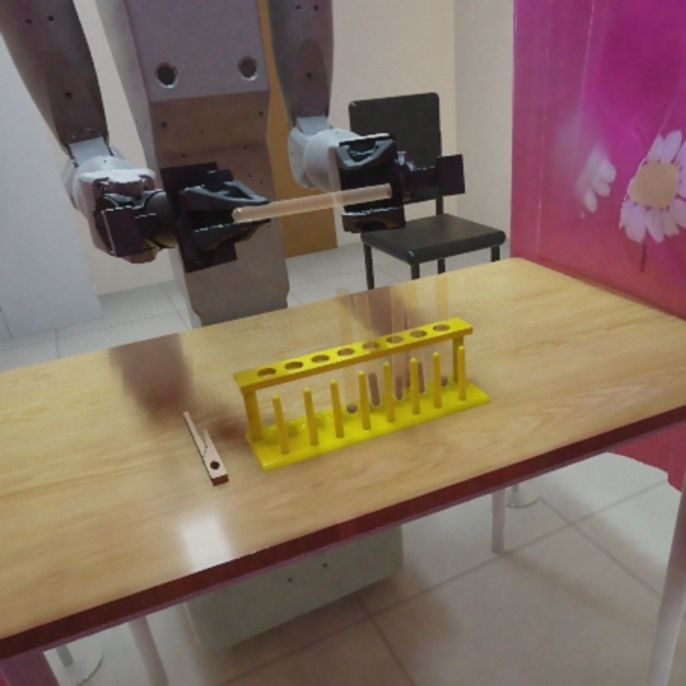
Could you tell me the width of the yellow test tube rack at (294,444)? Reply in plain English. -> That'd be about 0.102 metres.
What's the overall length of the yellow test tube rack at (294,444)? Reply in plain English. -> It's about 0.286 metres long.
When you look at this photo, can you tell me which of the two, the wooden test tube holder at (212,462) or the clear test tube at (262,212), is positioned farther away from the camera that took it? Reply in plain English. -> Looks like the wooden test tube holder.
